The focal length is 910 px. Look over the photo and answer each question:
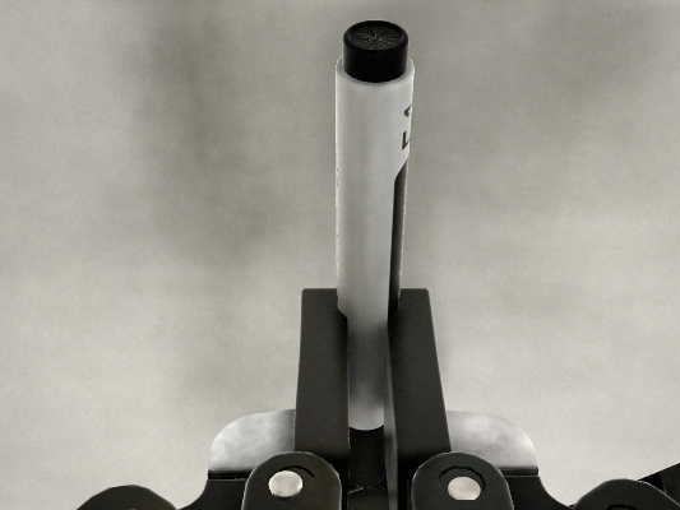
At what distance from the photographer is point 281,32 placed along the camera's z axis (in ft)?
0.48

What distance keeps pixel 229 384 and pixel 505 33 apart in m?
0.10

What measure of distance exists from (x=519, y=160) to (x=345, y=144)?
57mm

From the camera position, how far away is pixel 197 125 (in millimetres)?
160

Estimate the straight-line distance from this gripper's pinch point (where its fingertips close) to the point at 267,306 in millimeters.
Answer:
43

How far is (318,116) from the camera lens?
15.9cm

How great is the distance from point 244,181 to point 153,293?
3.7cm

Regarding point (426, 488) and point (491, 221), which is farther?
point (491, 221)

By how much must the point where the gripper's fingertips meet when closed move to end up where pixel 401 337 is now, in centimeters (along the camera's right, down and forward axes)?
(0.5, -0.1, -1.7)

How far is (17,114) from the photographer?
158 mm

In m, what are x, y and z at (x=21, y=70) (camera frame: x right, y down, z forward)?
(-0.054, -0.031, 0.152)

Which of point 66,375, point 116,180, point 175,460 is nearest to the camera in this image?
point 116,180

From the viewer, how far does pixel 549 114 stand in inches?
6.24

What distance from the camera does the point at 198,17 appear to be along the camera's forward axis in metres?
0.15

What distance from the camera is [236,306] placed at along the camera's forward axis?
19.2 centimetres

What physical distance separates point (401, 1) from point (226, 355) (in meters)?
0.09

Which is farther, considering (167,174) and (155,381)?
(155,381)

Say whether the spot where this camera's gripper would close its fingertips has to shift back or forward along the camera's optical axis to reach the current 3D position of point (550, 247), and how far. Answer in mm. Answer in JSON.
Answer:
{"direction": "forward", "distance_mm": 26}

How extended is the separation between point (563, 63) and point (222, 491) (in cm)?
8.9

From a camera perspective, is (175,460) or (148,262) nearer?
(148,262)

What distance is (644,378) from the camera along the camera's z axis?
209 millimetres

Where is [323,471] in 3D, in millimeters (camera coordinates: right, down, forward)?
(-2, 27, 112)

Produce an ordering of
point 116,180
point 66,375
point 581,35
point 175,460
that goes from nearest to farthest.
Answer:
1. point 581,35
2. point 116,180
3. point 66,375
4. point 175,460

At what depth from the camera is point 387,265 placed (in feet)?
0.43

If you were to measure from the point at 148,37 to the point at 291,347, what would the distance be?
8.0 centimetres

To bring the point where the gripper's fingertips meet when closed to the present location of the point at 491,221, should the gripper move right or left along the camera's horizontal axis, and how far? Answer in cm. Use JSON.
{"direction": "right", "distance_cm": 2.5}

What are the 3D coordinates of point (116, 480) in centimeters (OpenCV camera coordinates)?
(-5.9, 5.9, 23.8)
